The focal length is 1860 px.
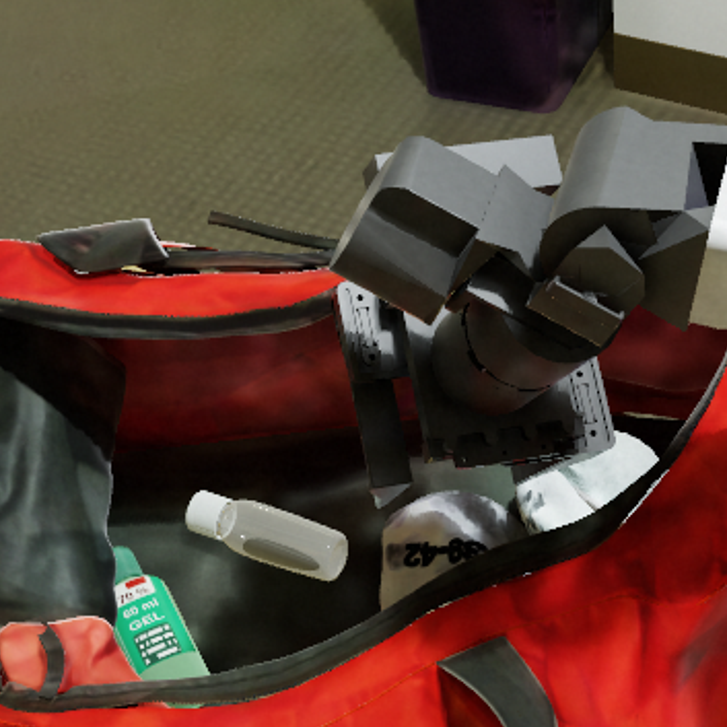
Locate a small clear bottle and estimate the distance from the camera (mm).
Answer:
(324, 548), 1047 mm

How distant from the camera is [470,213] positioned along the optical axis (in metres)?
0.77

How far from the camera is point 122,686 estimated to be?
0.95 meters

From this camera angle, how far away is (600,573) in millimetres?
895

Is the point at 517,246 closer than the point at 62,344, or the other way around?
the point at 517,246

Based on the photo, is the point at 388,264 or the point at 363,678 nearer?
the point at 388,264

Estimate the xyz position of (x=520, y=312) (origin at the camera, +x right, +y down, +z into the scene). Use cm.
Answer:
(6.6, -2.2, 78.7)

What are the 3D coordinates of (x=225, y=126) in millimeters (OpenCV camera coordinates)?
(-214, -367, 2863)

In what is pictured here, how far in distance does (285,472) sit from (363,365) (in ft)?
0.81

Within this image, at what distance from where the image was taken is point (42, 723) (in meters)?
0.93

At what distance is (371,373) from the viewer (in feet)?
2.94

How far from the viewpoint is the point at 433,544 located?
40.95 inches

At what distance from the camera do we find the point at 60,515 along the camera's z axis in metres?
1.02

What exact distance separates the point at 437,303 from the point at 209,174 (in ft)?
6.63

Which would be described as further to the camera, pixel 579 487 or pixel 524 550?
pixel 579 487

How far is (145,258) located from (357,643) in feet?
0.80

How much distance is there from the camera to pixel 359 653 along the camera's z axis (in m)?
0.93

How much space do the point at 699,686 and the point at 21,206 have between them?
6.620ft
